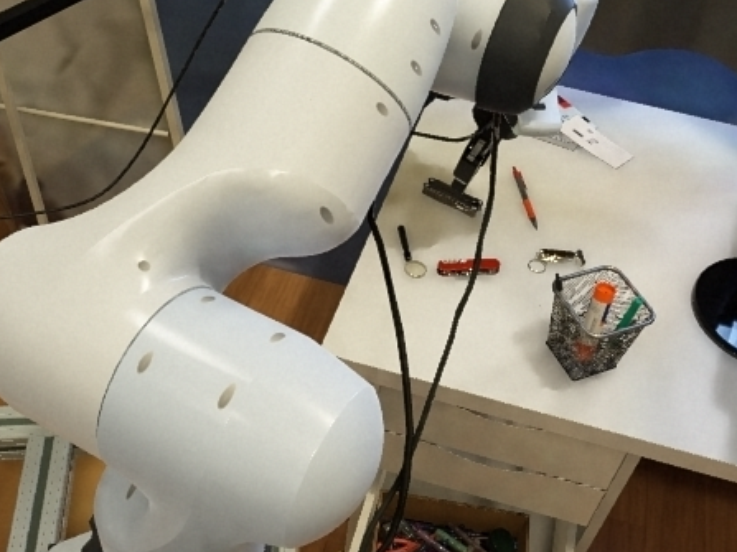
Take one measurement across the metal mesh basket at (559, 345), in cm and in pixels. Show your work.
Actual size ≈ 13.3 cm
Edge pixels: (550, 349), (635, 288)
Apparent size = √((635 − 550)² + (349 − 288)²) = 105 px
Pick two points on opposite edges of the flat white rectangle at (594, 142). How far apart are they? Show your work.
Actual size ≈ 12.9 cm
Edge pixels: (565, 120), (624, 164)
Apparent size = √((624 − 565)² + (164 − 120)²) = 74 px
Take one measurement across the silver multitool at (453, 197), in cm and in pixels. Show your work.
Actual size ≈ 9.6 cm
Edge pixels: (424, 183), (480, 210)
Apparent size = √((480 − 424)² + (210 − 183)²) = 62 px
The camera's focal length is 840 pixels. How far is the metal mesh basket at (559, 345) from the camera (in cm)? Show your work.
Distance from the camera = focal length × actual size / apparent size = 840 × 13.3 / 105 = 106.4 cm
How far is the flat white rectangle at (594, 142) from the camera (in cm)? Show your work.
Distance from the camera = focal length × actual size / apparent size = 840 × 12.9 / 74 = 146.4 cm
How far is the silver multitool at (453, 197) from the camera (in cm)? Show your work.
Distance from the camera = focal length × actual size / apparent size = 840 × 9.6 / 62 = 130.1 cm
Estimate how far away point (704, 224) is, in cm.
130.3
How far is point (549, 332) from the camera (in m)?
1.076
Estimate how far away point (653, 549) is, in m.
1.699
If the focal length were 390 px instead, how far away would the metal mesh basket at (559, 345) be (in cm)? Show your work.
Distance from the camera = focal length × actual size / apparent size = 390 × 13.3 / 105 = 49.4 cm
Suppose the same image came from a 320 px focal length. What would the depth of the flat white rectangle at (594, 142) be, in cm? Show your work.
Distance from the camera = focal length × actual size / apparent size = 320 × 12.9 / 74 = 55.8 cm
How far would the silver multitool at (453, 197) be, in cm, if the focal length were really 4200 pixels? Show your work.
Distance from the camera = focal length × actual size / apparent size = 4200 × 9.6 / 62 = 650.3 cm
